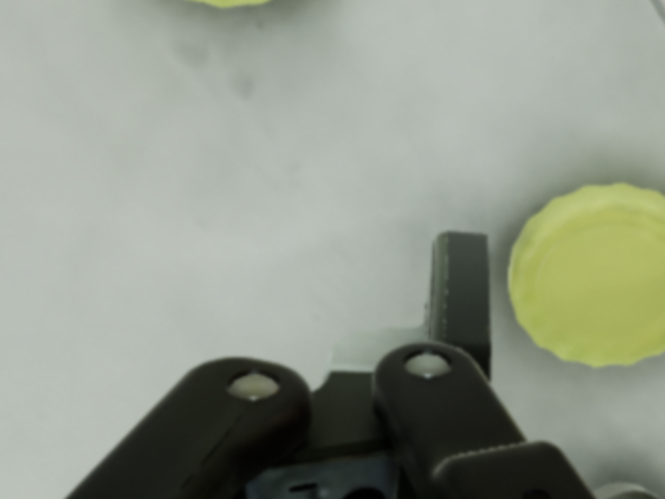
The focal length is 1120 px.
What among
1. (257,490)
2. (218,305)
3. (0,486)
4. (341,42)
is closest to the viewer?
(257,490)

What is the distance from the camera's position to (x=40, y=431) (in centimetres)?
21.3

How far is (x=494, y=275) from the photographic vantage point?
0.603 ft

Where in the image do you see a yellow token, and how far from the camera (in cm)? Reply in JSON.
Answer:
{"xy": [605, 256], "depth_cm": 17.3}

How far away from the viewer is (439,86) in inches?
6.56

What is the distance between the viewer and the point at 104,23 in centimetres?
16.8

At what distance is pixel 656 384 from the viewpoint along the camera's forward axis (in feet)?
0.63

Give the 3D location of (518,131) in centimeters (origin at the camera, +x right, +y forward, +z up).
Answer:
(2.8, 16.9, 1.8)

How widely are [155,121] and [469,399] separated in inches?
3.18

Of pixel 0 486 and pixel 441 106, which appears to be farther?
pixel 0 486

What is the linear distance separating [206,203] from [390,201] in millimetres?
29

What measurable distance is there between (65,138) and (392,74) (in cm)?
5.2

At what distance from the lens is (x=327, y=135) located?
17.3 cm

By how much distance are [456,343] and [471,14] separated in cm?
5.3

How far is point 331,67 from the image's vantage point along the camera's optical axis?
0.17m

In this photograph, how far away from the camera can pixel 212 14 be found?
165mm

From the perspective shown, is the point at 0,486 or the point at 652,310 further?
the point at 0,486

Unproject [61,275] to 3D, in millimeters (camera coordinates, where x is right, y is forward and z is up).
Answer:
(-45, 193, -4)
